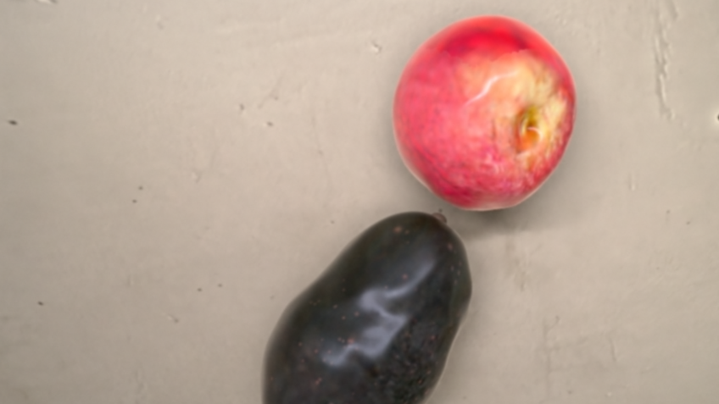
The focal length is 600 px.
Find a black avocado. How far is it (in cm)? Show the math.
Location: (378, 362)
Endpoints: (313, 278), (431, 396)
Size in pixels = sqrt((431 - 313)^2 + (396 - 278)^2) = 167 px
Actual size: about 5.4 cm
Distance from the camera = focal length * actual size / size in pixels = 600 * 5.4 / 167 = 19.4 cm
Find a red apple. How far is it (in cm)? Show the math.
Location: (464, 79)
Endpoints: (417, 179), (551, 44)
Size in pixels = sqrt((551 - 417)^2 + (179 - 44)^2) = 190 px
Actual size: about 5.2 cm
Distance from the camera = focal length * actual size / size in pixels = 600 * 5.2 / 190 = 16.4 cm
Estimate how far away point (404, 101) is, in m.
0.170
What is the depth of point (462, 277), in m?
0.190
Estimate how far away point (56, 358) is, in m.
0.238
